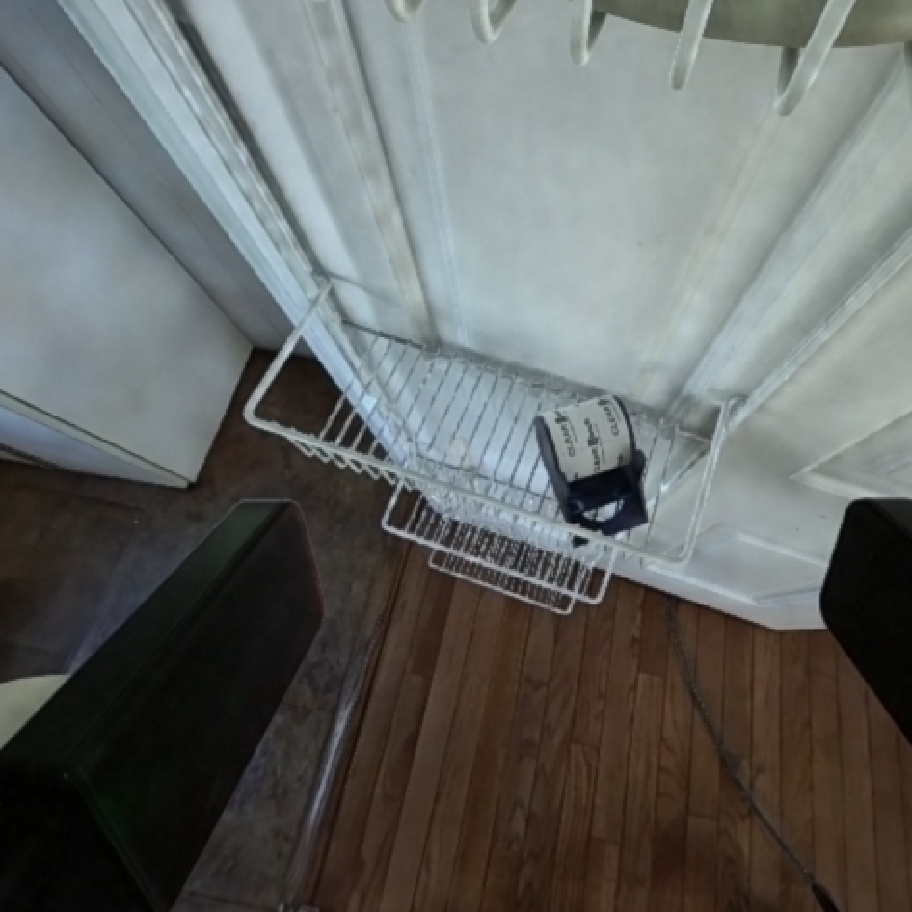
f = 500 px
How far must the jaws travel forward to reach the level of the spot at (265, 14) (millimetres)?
About 182 millimetres along the axis.
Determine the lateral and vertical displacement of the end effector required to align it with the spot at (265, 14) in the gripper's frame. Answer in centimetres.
It's 11.3 centimetres left and 12.0 centimetres up.
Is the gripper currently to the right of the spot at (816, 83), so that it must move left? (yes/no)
no
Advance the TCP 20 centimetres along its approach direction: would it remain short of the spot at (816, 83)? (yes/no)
no
